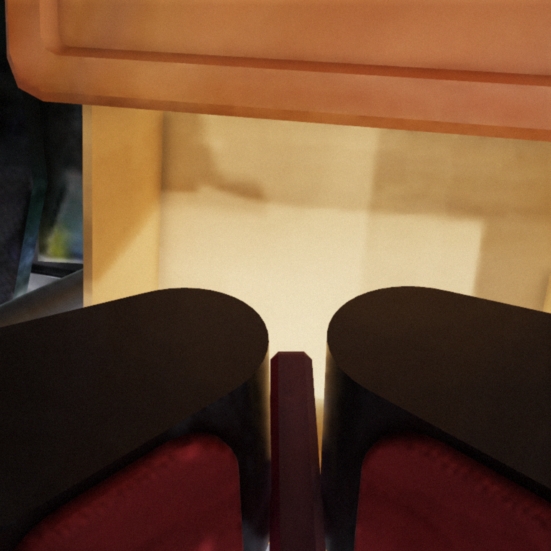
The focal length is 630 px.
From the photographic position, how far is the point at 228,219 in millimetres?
184

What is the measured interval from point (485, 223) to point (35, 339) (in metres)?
0.125

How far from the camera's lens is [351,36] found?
0.371 ft

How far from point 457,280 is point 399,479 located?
10.9 centimetres

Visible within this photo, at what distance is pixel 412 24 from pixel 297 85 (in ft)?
0.074

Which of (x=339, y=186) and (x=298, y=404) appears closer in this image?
(x=298, y=404)

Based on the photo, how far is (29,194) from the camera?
312 mm

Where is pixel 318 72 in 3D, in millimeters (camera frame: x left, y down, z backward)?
(-8, -37, -113)

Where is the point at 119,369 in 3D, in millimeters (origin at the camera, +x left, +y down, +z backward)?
(19, 12, -77)

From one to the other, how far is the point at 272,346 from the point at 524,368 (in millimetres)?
119

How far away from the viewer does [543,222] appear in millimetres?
165

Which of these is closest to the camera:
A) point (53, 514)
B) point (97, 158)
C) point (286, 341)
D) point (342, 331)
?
point (53, 514)

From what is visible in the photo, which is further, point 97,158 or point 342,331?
point 97,158

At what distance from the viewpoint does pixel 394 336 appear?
0.269 ft

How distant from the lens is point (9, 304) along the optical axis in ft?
0.612

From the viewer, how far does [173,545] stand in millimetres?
74

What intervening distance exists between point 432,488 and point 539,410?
15 millimetres

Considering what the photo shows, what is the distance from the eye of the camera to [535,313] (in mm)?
86

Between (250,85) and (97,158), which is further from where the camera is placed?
(97,158)

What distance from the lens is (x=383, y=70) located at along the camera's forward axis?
0.112 m

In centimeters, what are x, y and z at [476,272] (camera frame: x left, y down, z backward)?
(-5.5, -0.1, -17.2)

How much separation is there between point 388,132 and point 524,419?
113 millimetres

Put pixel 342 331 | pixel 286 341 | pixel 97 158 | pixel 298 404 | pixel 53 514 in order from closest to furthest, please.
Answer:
pixel 53 514 → pixel 342 331 → pixel 298 404 → pixel 97 158 → pixel 286 341
